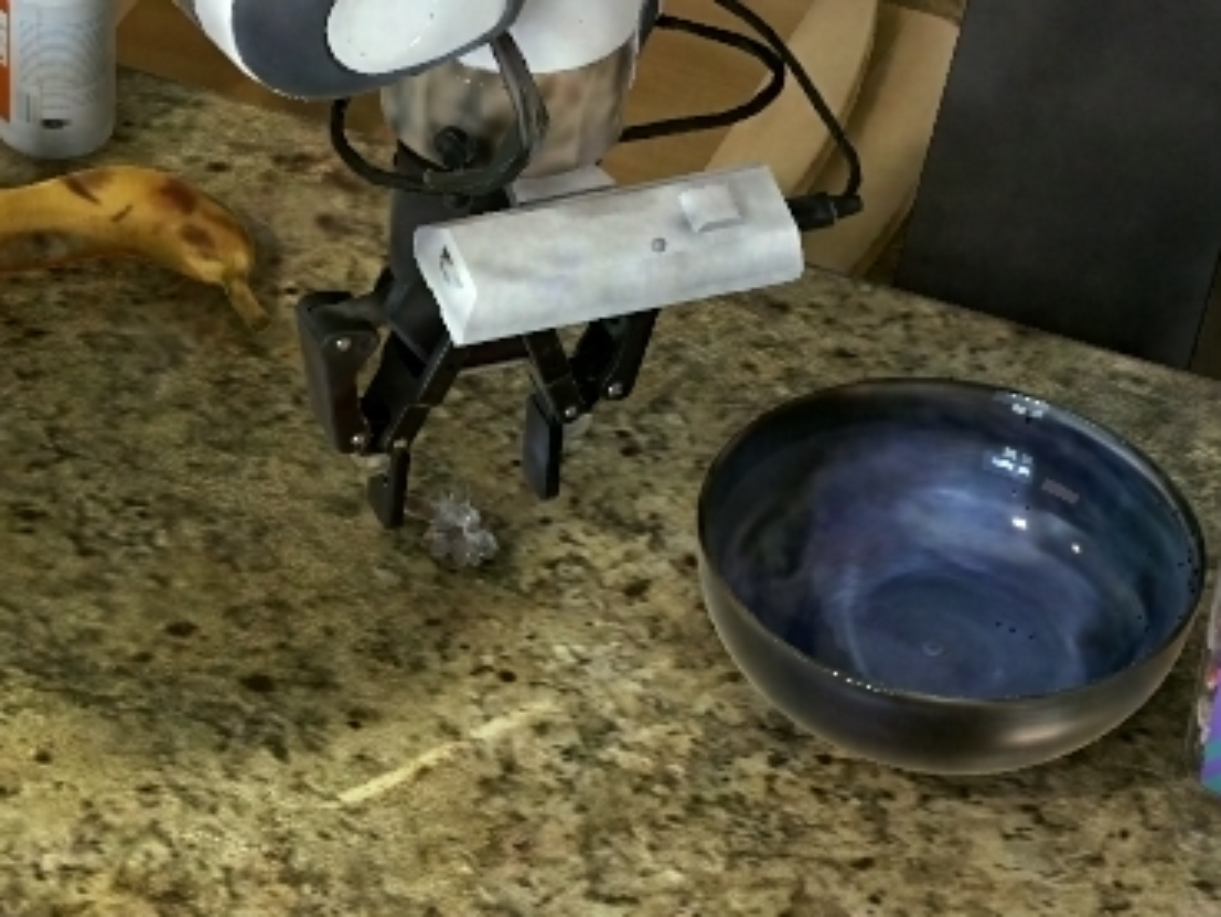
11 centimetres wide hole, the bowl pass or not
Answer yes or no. No
